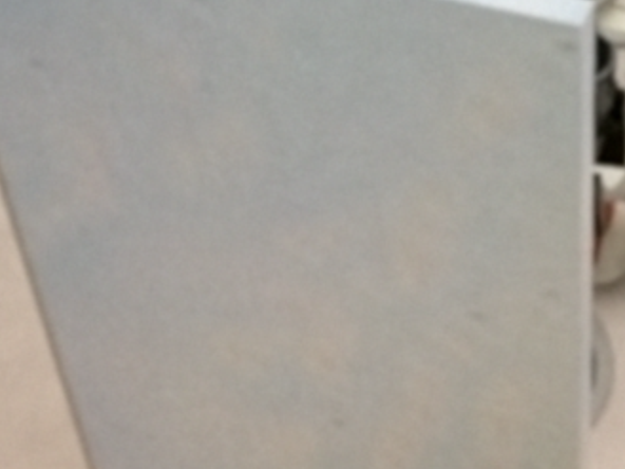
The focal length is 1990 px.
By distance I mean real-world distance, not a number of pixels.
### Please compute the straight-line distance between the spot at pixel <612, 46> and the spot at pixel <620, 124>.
8 centimeters

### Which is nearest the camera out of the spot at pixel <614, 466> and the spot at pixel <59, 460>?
The spot at pixel <614, 466>

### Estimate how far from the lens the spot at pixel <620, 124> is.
117 centimeters

